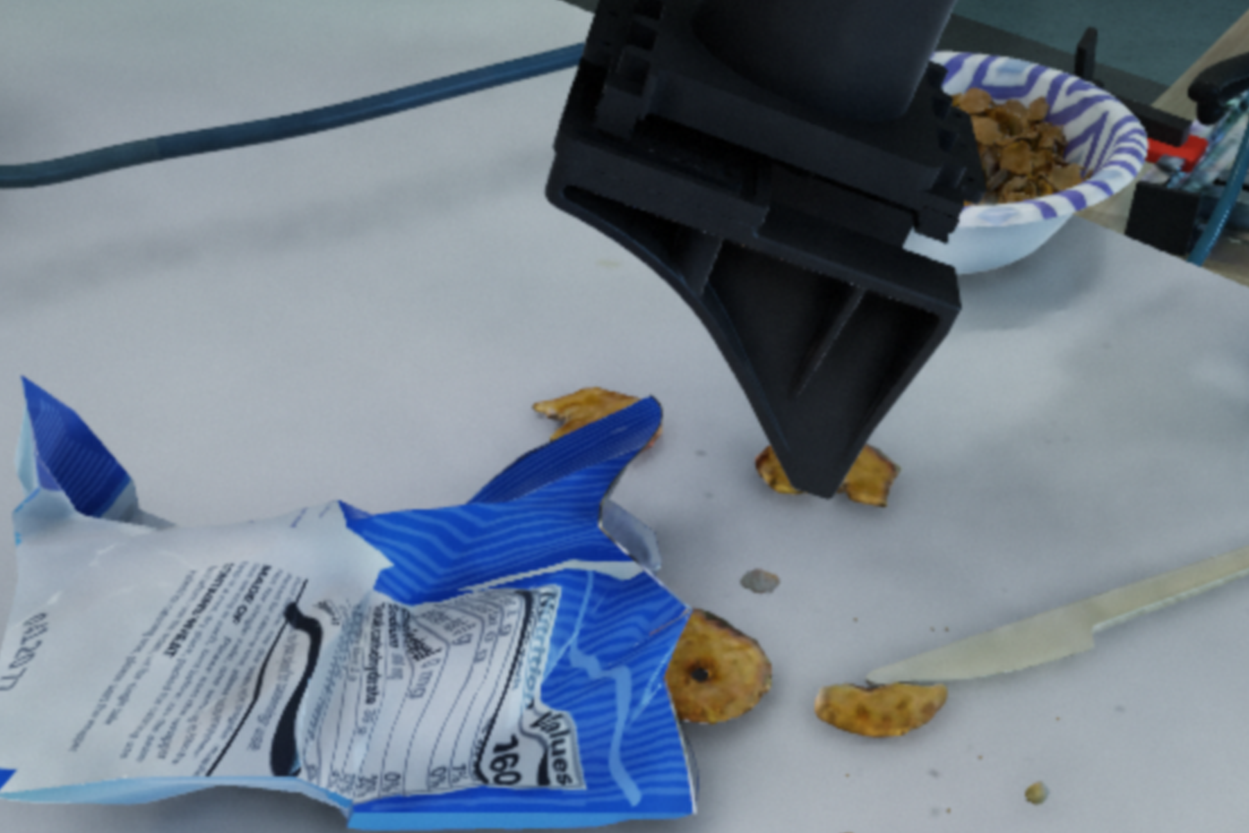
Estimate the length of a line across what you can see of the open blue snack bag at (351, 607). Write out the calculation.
Physical size ≈ 15.3 cm
Edges: (13, 598), (690, 617)
Size in the image = √((690 − 13)² + (617 − 598)²) = 677 px
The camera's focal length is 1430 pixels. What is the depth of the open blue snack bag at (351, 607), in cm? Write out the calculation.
Distance from the camera = focal length × physical size ÷ size in the image = 1430 × 15.3 ÷ 677 = 32.3 cm
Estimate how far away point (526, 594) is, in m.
0.332
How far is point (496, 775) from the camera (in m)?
0.329
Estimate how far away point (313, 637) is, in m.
0.322
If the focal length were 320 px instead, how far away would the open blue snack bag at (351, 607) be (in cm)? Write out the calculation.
Distance from the camera = focal length × physical size ÷ size in the image = 320 × 15.3 ÷ 677 = 7.2 cm
